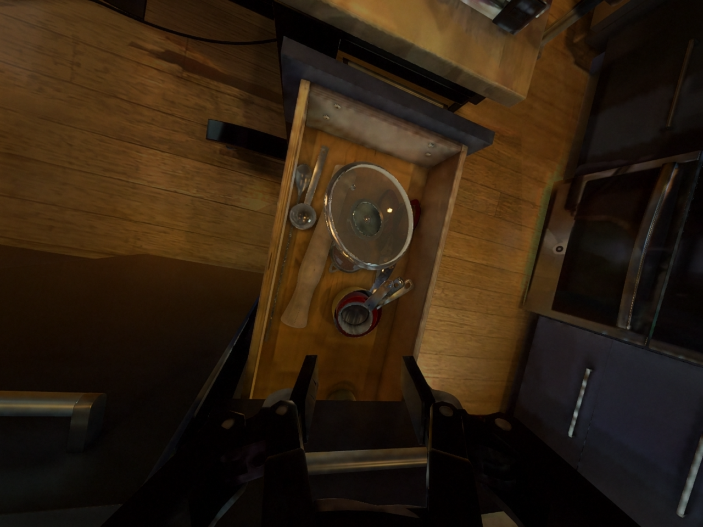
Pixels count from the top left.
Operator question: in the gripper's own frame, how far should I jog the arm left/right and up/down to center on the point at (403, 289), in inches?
3.5 inches to the right, then 0.7 inches down

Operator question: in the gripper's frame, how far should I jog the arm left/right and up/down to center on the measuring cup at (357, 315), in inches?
0.3 inches to the right, then 2.6 inches down

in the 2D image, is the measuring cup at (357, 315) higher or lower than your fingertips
higher

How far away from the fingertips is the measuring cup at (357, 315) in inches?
10.4 inches

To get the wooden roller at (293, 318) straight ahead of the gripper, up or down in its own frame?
down

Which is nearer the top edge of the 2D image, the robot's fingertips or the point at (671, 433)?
the robot's fingertips

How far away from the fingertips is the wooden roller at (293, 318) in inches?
9.6 inches

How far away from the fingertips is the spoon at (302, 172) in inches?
13.0 inches

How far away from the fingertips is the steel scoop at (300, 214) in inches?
11.9 inches

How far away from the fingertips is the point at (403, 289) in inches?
10.7 inches

